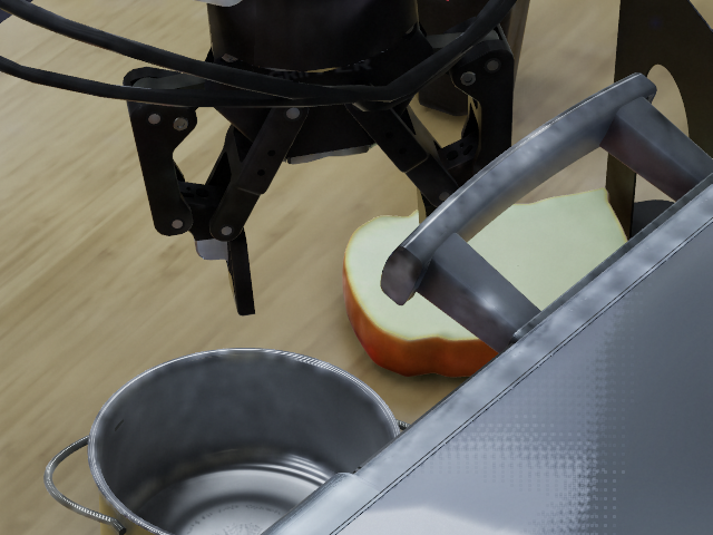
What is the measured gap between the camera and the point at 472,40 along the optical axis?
0.883 m

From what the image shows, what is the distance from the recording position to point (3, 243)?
3.894ft

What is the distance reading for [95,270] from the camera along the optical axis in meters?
1.172

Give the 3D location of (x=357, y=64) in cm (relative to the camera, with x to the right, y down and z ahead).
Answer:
(0.0, -7.3, 92.3)

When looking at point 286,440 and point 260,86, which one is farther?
point 286,440

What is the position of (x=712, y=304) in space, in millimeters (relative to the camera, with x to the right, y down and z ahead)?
(104, 11, 750)

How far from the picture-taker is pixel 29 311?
3.758 feet

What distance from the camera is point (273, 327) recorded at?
1141mm

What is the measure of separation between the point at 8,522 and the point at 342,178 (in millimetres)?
284

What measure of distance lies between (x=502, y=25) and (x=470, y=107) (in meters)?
0.293

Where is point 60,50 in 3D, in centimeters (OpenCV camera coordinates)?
(-15.3, -11.2, 132.6)

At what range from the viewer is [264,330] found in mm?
1139

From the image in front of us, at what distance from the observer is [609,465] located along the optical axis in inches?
27.12

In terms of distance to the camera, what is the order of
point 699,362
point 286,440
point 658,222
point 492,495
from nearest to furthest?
1. point 492,495
2. point 699,362
3. point 658,222
4. point 286,440

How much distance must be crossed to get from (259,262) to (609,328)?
457 mm

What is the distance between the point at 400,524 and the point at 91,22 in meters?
0.726

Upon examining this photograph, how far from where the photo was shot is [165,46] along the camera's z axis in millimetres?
1332

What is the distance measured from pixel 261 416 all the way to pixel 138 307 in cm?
12.1

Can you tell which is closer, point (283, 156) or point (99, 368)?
point (283, 156)

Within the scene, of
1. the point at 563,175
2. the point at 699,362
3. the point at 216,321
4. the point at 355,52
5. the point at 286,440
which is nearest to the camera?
the point at 699,362

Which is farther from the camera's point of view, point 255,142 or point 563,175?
point 563,175

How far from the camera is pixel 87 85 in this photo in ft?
2.735

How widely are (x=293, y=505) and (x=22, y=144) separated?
0.298 metres
